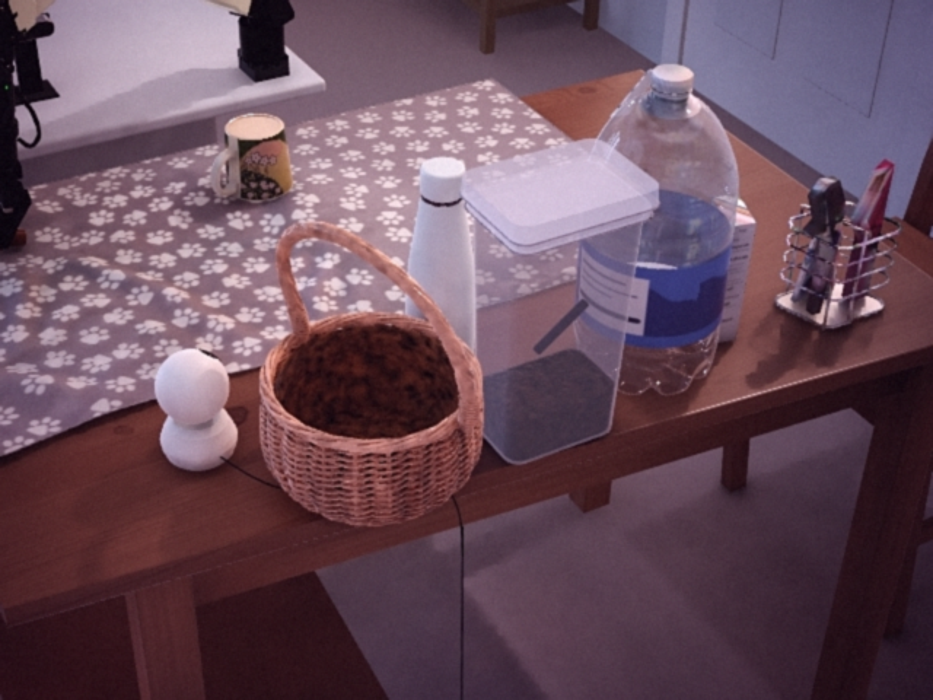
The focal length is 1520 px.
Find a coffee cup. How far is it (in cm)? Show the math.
Location: (263, 136)
Edge pixels: (251, 113), (251, 200)
Size in the image = 200 - 113 = 87 px
Physical size ≈ 10.7 cm
Distance from the camera = focal length · physical size / size in the image = 1520 · 10.7 / 87 = 186.9 cm
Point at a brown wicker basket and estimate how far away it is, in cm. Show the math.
Location: (362, 457)
Edge pixels: (371, 245), (371, 526)
Size in the image = 526 - 245 = 281 px
Physical size ≈ 25.3 cm
Distance from the camera = focal length · physical size / size in the image = 1520 · 25.3 / 281 = 136.9 cm
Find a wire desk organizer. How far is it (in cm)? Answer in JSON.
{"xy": [841, 312], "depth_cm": 166.2}
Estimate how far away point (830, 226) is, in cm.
158.8
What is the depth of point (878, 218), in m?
1.617
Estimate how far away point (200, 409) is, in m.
1.385
